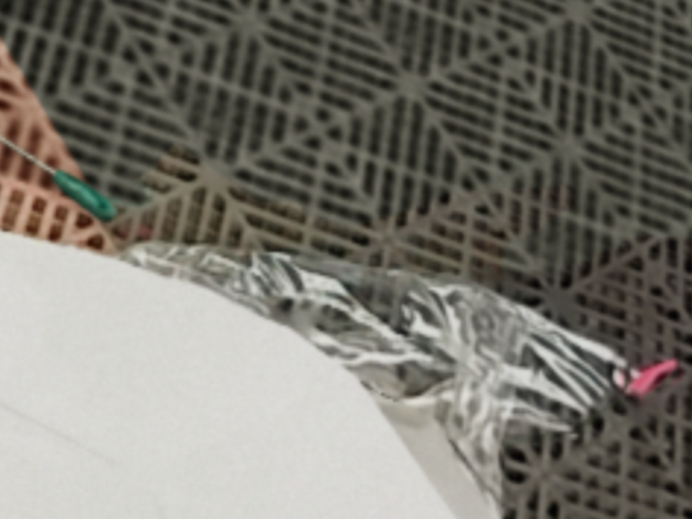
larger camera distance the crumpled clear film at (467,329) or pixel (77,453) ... the crumpled clear film at (467,329)
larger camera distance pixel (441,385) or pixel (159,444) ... pixel (441,385)
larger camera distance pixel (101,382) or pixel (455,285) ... pixel (455,285)
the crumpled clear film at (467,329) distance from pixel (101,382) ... 0.57 m
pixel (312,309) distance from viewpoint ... 1.78 m
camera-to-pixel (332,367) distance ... 1.74 m
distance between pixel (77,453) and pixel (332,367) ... 0.39 m
